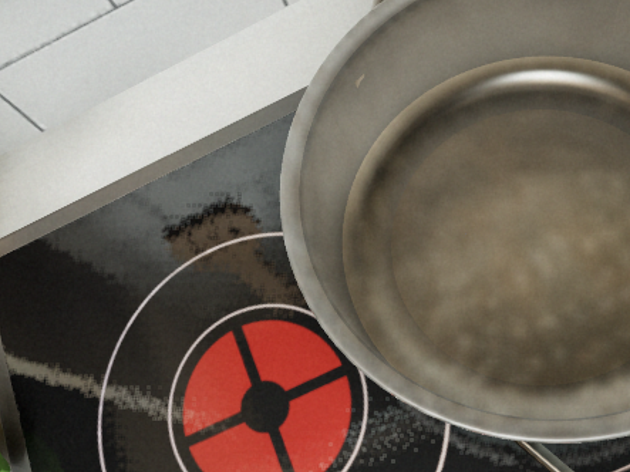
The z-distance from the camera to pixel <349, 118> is 21cm.
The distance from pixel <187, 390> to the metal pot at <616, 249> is 13cm.
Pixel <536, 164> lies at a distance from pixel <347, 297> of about 7cm.
